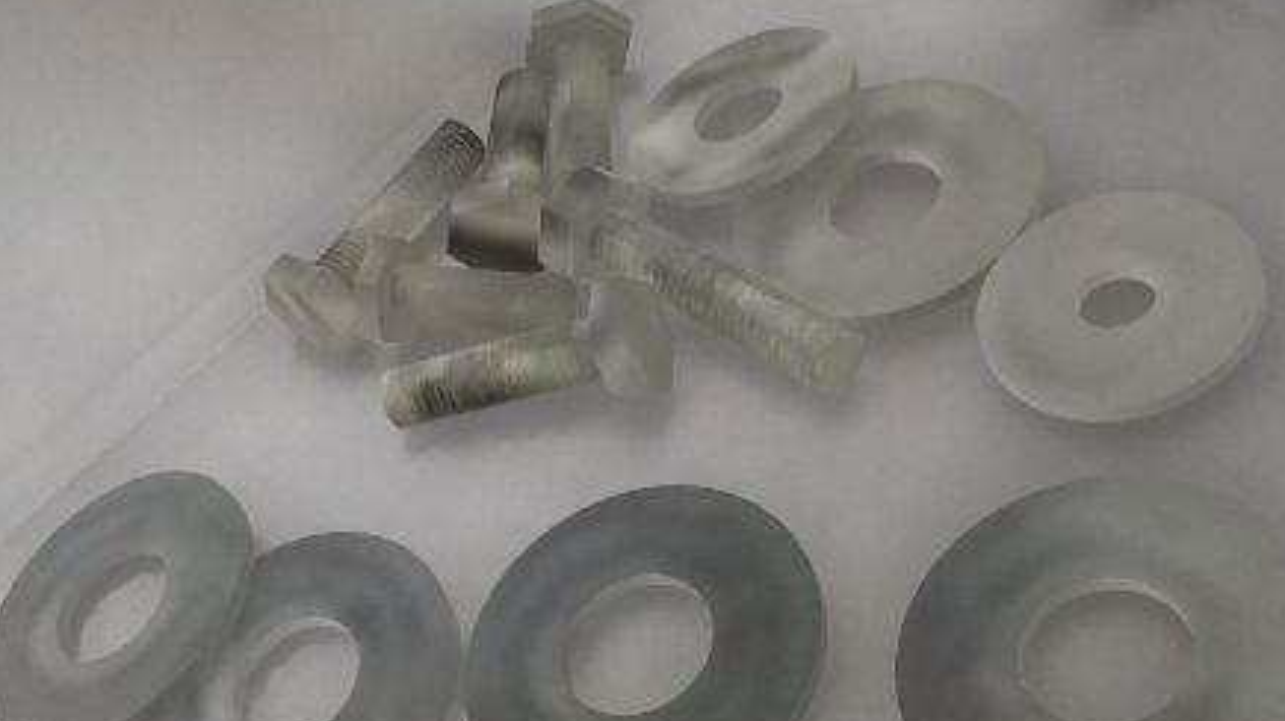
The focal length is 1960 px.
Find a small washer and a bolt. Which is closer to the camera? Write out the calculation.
Small washer: at (1156, 252), depth ~ 15.1 cm
Bolt: at (388, 305), depth ~ 17.9 cm
Compare the depths: 15.1 < 17.9
Answer: small washer
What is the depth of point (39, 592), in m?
0.184
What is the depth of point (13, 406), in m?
0.189
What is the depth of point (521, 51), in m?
0.198
